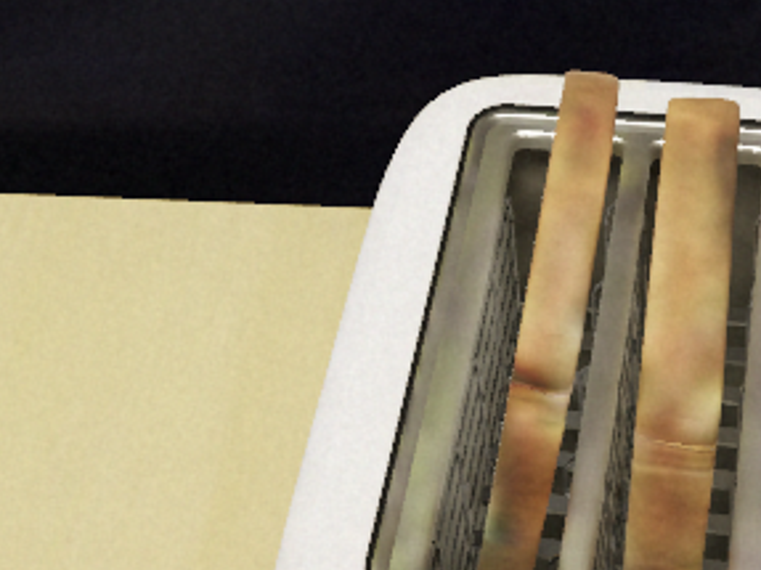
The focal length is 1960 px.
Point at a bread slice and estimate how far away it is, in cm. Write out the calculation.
Position in the image: (669, 444)
Opposite edges: (642, 352), (723, 359)
Apparent size = √((723 - 642)² + (359 - 352)²) = 81 px
Actual size ≈ 1.7 cm
Depth = focal length × actual size / apparent size = 1960 × 1.7 / 81 = 41.1 cm
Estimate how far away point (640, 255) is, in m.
0.533
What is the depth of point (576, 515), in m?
0.437
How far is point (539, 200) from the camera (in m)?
0.544
